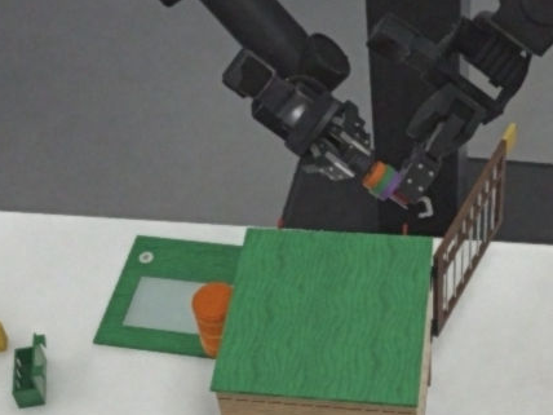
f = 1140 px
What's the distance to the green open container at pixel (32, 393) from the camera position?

~1.27 m.

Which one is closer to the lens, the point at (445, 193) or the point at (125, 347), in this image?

The point at (125, 347).

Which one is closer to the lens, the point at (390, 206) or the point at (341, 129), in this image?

The point at (341, 129).

